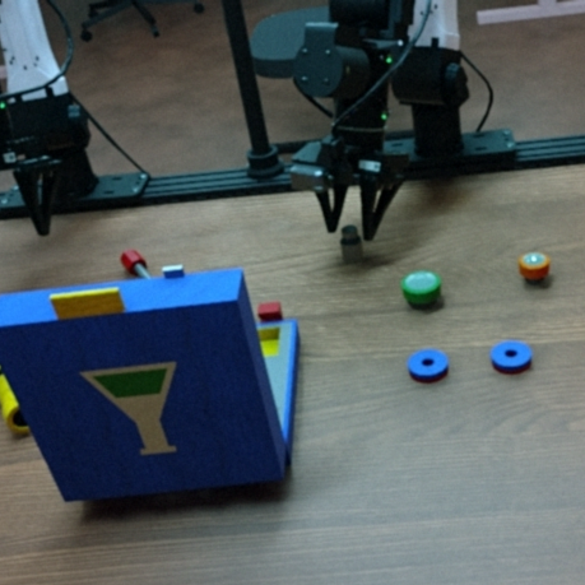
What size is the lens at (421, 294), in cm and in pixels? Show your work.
Real span ≈ 4.1 cm
Endpoints: (421, 271), (421, 310)
Span in the image = 310 - 271 = 39 px
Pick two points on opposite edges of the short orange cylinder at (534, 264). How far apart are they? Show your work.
Real span ≈ 3.5 cm
Endpoints: (534, 252), (534, 285)
Span in the image = 285 - 252 = 33 px
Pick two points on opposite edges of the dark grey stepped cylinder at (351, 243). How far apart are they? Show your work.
Real span ≈ 4.5 cm
Endpoints: (348, 224), (354, 263)
Span in the image = sqrt((354 - 348)^2 + (263 - 224)^2) = 39 px
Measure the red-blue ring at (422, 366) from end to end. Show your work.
Real span ≈ 3.8 cm
Endpoints: (408, 366), (448, 366)
Span in the image = 448 - 408 = 40 px
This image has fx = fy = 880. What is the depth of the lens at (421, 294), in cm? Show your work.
Depth = focal length * real span / span in the image = 880 * 4.1 / 39 = 92.5 cm
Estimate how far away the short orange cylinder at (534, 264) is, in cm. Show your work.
Depth = focal length * real span / span in the image = 880 * 3.5 / 33 = 93.3 cm
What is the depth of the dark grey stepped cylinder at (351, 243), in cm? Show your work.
Depth = focal length * real span / span in the image = 880 * 4.5 / 39 = 101.5 cm
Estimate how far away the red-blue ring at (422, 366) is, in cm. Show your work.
Depth = focal length * real span / span in the image = 880 * 3.8 / 40 = 83.6 cm
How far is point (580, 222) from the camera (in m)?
1.031
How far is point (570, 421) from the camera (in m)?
0.764
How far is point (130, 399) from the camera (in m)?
0.652
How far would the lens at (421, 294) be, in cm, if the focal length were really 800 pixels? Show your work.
Depth = focal length * real span / span in the image = 800 * 4.1 / 39 = 84.1 cm
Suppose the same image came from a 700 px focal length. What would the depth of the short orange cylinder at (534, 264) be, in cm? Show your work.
Depth = focal length * real span / span in the image = 700 * 3.5 / 33 = 74.2 cm
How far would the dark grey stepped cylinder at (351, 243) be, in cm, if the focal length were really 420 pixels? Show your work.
Depth = focal length * real span / span in the image = 420 * 4.5 / 39 = 48.5 cm
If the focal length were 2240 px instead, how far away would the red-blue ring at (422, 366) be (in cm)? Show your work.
Depth = focal length * real span / span in the image = 2240 * 3.8 / 40 = 212.8 cm
